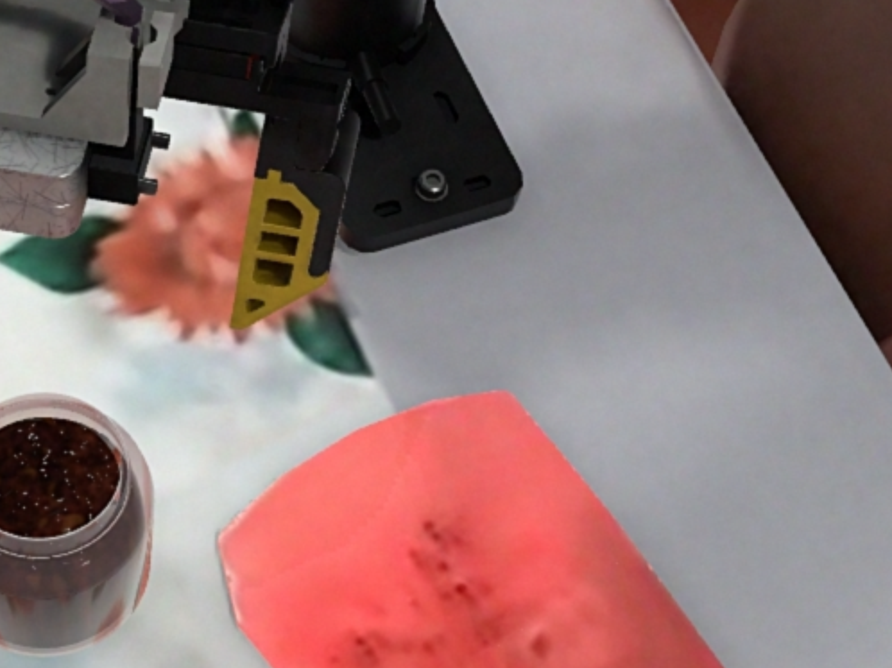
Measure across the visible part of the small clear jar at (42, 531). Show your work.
Actual size ~ 8.5 cm
Edge pixels: (42, 392), (42, 657)
Size in the image = 657 - 392 = 265 px
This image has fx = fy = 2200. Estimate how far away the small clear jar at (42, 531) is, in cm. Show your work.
Depth = focal length * actual size / size in the image = 2200 * 8.5 / 265 = 70.6 cm
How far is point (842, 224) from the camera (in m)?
0.820
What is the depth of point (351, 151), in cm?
62.7
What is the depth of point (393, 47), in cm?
80.9
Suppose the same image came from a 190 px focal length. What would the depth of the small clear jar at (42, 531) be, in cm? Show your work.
Depth = focal length * actual size / size in the image = 190 * 8.5 / 265 = 6.1 cm
